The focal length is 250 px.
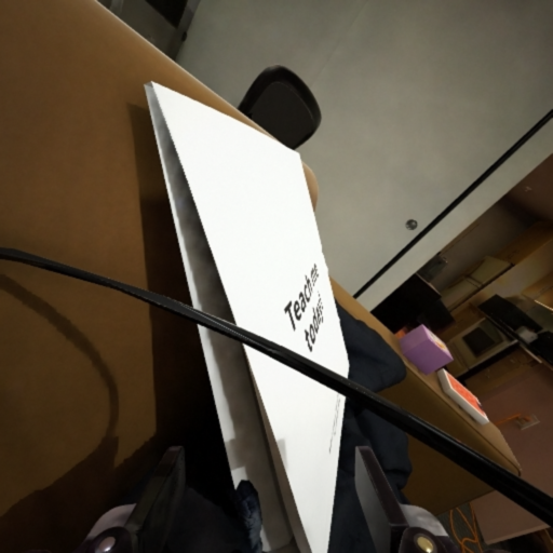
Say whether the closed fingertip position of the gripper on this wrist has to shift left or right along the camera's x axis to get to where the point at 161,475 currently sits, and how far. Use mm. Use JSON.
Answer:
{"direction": "left", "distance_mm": 43}

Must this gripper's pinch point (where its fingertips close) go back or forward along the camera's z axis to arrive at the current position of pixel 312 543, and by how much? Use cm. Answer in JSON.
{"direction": "forward", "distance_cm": 3.0}

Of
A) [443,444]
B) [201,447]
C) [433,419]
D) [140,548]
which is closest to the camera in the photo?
[443,444]

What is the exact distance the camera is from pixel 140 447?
0.568ft

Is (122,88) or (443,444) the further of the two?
(122,88)

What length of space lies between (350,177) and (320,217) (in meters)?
0.32

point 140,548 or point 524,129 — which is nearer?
point 140,548

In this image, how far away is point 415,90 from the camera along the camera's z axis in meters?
1.40

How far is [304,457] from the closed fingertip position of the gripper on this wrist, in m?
0.05

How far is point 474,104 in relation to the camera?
4.338 ft

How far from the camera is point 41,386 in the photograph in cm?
9.6

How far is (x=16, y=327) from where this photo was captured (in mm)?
83

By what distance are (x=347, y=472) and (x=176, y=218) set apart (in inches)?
13.60

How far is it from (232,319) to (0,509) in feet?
0.38

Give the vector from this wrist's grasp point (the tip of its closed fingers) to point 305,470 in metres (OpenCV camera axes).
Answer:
(0.022, 0.036, 0.031)

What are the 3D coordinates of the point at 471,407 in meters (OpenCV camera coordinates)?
(0.379, 0.255, 0.479)

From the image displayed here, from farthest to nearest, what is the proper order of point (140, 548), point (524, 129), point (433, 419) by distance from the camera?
1. point (524, 129)
2. point (433, 419)
3. point (140, 548)

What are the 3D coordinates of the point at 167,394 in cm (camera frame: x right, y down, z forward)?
(-8.0, 8.7, 18.1)

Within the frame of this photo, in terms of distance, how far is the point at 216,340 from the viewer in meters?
0.13

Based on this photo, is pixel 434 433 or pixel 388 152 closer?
pixel 434 433

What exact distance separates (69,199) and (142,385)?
114mm

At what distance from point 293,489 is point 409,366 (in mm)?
430

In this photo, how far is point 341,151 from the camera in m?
1.60

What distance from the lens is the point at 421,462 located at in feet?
1.70

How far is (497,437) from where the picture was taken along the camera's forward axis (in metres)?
0.50

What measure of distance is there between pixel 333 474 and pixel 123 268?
24.0 centimetres

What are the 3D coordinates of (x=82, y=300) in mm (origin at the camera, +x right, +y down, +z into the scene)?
(-80, 10, 101)
